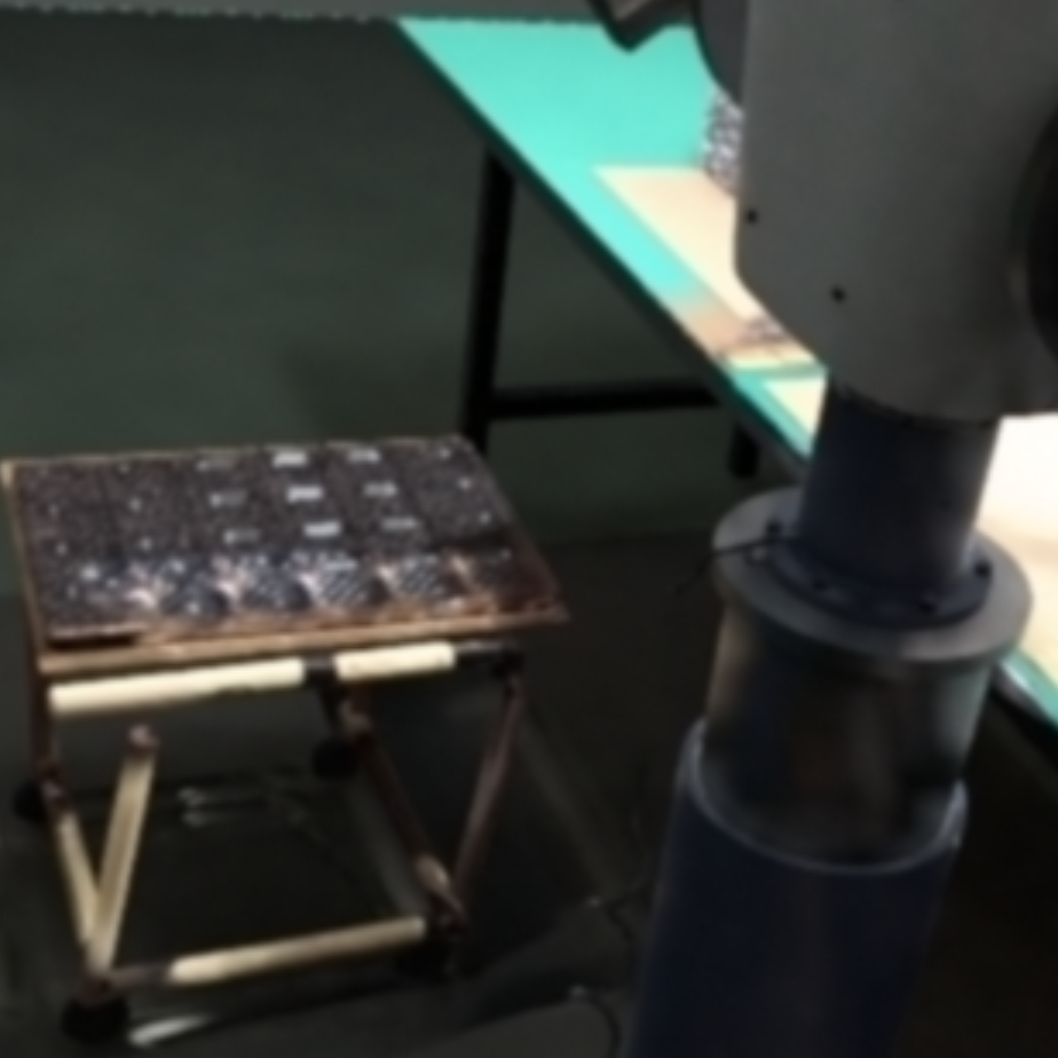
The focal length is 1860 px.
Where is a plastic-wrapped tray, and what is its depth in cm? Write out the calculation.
Pixel: (362, 547)
Edges: (27, 560), (515, 517)
Size in pixels = sqrt((515 - 27)^2 + (560 - 517)^2) = 490 px
Physical size: about 48.1 cm
Distance = focal length * physical size / size in pixels = 1860 * 48.1 / 490 = 182.6 cm
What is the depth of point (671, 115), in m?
2.371
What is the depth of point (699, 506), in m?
3.044
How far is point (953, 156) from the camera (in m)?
0.816
